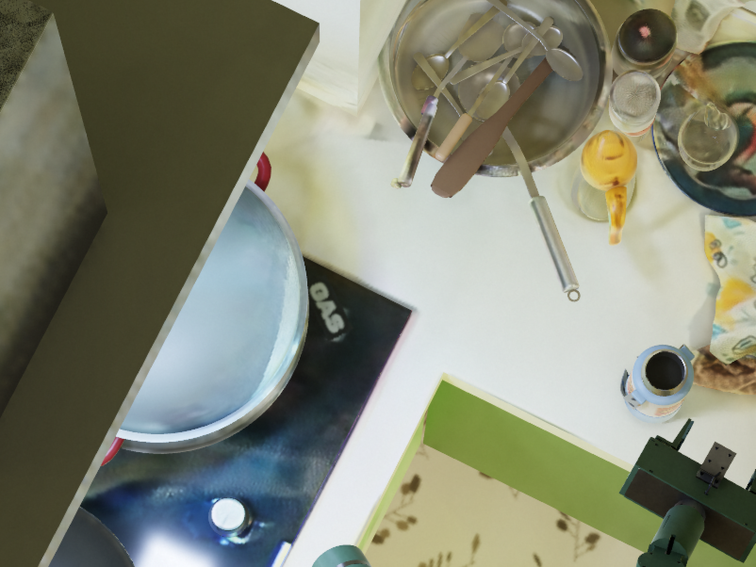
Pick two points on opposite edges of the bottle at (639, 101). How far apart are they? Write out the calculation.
Real size ≈ 5.9 cm
Opposite edges: (608, 101), (659, 101)
Size in the image = 659 − 608 = 51 px
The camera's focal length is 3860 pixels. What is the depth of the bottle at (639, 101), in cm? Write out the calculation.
Depth = focal length × real size / size in the image = 3860 × 5.9 / 51 = 446.5 cm
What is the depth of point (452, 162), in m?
4.474
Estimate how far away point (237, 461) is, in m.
4.529
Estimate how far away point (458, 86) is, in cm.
458.1
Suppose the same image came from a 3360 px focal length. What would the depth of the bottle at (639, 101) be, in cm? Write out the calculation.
Depth = focal length × real size / size in the image = 3360 × 5.9 / 51 = 388.7 cm
